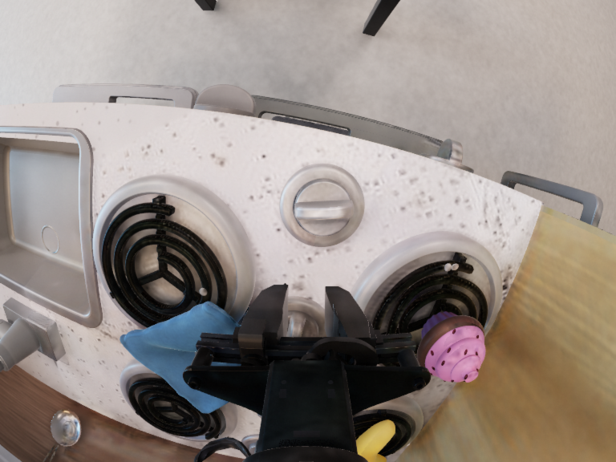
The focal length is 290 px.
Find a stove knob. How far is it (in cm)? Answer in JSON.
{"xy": [329, 216], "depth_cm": 16.4}
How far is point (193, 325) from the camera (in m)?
0.170
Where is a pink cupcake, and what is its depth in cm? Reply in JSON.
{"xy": [448, 350], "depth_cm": 15.0}
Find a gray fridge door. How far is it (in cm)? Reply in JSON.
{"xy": [555, 188], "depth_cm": 21.5}
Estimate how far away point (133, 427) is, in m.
0.271
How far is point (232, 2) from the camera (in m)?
0.614
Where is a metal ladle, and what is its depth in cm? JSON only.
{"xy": [60, 431], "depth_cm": 20.7}
